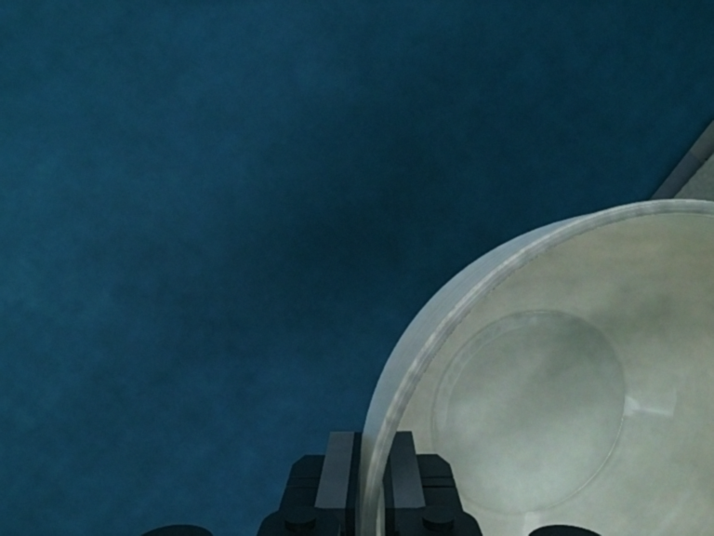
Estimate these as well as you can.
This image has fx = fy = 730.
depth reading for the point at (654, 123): 10 in
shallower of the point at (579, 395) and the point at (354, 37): The point at (579, 395)
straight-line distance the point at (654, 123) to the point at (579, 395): 4 in
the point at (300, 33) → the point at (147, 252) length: 3 in
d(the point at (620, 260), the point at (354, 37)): 4 in
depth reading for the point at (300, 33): 9 in
